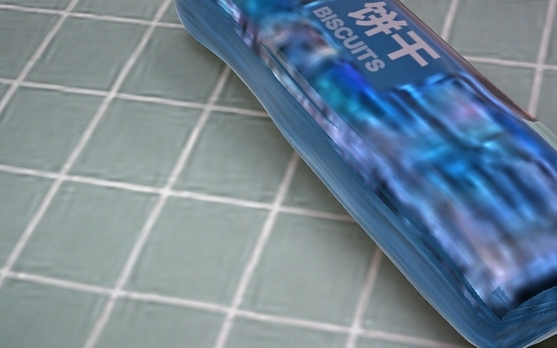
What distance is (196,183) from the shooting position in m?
0.43

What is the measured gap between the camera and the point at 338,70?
0.40m

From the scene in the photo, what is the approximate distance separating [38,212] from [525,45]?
0.20 metres

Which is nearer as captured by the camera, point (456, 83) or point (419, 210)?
point (419, 210)

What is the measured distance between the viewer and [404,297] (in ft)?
1.26

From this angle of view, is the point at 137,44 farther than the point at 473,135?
Yes

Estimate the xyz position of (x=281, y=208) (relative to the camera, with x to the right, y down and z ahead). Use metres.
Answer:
(0.001, 0.012, 0.418)

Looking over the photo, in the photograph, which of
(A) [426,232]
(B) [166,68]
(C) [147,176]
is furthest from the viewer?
(B) [166,68]

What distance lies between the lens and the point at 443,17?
495 mm

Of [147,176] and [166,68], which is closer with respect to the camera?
[147,176]

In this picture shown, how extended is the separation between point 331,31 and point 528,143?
0.277 feet

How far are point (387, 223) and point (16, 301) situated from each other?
0.12m

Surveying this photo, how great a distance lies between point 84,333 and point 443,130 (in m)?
0.13

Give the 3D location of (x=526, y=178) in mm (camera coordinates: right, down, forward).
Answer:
(72, 1, 360)

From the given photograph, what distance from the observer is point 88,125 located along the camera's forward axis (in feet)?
1.50

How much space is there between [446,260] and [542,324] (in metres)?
0.03

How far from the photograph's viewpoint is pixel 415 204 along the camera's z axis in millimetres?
360

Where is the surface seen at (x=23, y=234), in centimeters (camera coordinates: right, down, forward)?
(-8.5, 2.0, 41.5)

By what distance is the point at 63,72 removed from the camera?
1.582 feet

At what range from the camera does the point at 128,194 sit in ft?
1.40

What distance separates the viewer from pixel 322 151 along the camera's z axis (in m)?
0.40

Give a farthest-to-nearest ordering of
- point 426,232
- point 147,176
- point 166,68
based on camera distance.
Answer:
point 166,68 > point 147,176 > point 426,232

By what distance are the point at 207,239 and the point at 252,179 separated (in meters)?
0.03
